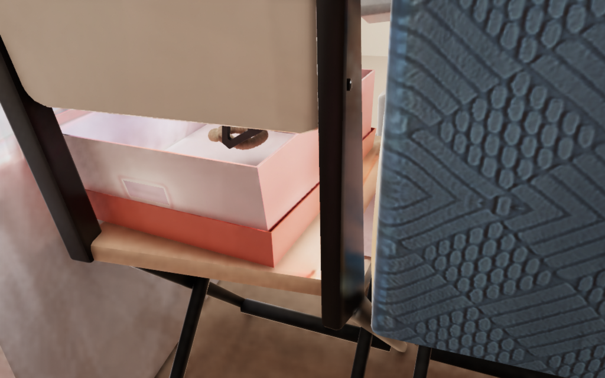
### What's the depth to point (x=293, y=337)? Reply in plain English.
Somewhere near 1030 mm.

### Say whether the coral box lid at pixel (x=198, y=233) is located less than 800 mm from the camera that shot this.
yep

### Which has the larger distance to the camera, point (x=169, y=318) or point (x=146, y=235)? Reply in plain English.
Point (x=169, y=318) is more distant.

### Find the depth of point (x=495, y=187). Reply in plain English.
332 mm from the camera.

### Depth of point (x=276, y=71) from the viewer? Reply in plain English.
I'd estimate 373 mm.

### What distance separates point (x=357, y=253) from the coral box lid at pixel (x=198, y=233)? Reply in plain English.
Looks like 189 mm.

